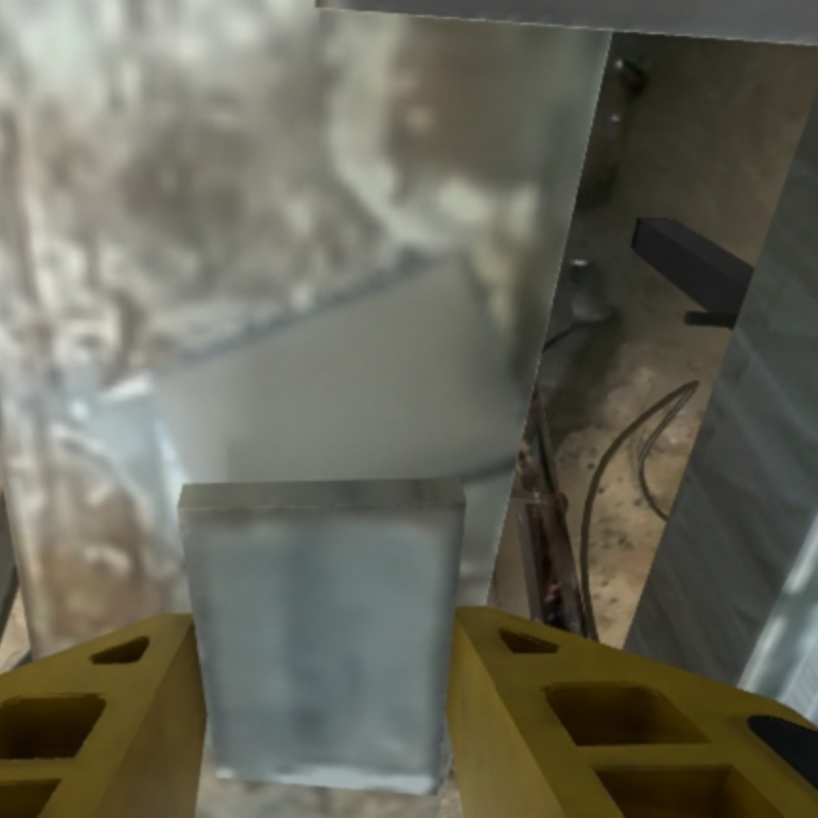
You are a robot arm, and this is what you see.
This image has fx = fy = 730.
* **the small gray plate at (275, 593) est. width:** 31 millimeters
